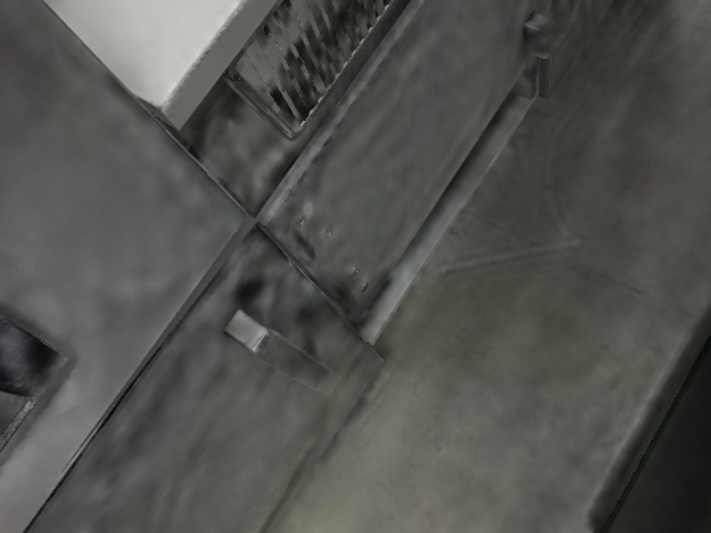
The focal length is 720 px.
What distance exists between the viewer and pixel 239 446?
392 mm

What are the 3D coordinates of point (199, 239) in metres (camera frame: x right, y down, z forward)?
(-0.055, -0.010, 0.253)

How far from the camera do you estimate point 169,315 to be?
10.33 inches

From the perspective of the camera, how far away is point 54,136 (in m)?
0.174

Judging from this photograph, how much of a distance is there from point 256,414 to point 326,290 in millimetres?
77

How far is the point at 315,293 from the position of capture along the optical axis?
1.218 feet

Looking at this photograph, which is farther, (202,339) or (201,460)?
(201,460)

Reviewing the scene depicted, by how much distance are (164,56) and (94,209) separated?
1.87 inches

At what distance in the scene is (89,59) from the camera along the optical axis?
170 mm

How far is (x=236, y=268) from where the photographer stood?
0.939 feet

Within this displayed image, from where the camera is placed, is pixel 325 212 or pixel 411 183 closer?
pixel 325 212

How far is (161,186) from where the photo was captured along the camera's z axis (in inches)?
8.63

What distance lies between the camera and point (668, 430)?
0.526 m

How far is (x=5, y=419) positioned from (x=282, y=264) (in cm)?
13.3

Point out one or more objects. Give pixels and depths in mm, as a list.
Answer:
- cabinet door (479,54): 390 mm

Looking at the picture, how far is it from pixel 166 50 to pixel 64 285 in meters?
0.073

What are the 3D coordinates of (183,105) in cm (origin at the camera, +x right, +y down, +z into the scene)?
(-4.9, -4.6, 20.4)

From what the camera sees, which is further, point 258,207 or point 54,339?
point 258,207
